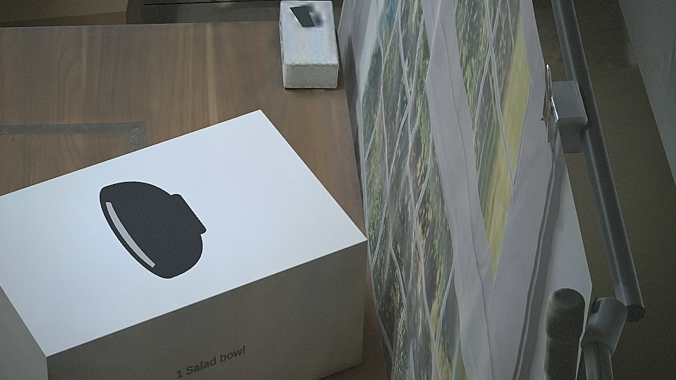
more remote of the surface at x=514, y=345 and the small white box at x=303, y=53 ... the small white box at x=303, y=53
further back: the surface at x=385, y=129 or the surface at x=591, y=243 ... the surface at x=591, y=243
distant one of the surface at x=592, y=224, the surface at x=389, y=174 ... the surface at x=592, y=224
